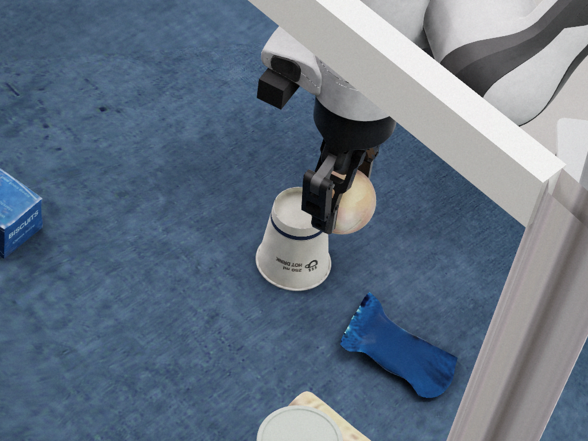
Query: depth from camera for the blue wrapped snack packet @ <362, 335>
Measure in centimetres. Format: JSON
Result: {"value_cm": 220}
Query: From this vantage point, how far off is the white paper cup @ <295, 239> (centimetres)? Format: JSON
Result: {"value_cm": 220}
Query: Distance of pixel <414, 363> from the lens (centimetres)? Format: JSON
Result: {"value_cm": 219}
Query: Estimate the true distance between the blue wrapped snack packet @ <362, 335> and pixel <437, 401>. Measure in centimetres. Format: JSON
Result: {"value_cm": 10}
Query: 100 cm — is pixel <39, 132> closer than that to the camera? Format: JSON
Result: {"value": false}
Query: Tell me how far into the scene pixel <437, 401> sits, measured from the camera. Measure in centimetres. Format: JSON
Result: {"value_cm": 218}
